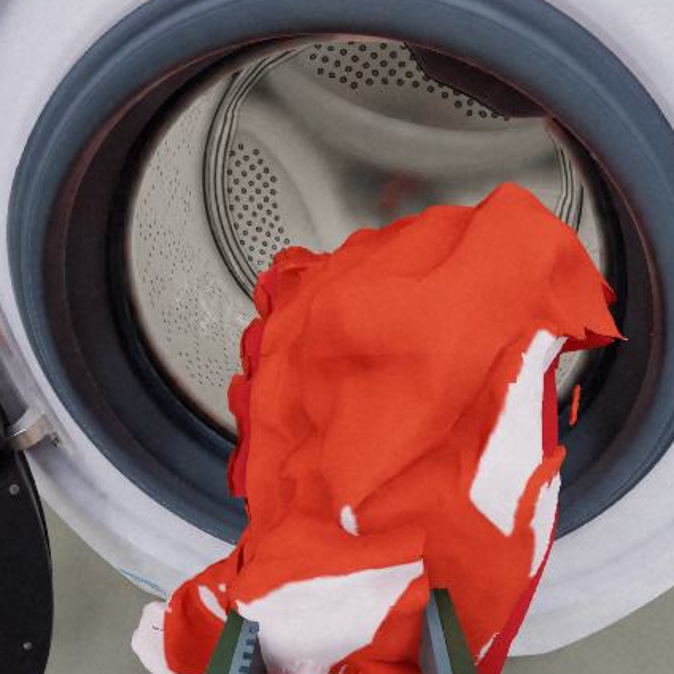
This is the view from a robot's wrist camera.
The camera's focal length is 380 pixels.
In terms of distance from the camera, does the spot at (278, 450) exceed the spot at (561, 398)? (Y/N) N
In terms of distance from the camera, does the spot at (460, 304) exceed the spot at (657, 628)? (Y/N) N
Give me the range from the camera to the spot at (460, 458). Close to 0.075 m.
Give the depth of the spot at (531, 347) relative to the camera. 0.071 m or so.
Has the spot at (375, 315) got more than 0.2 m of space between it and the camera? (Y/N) N
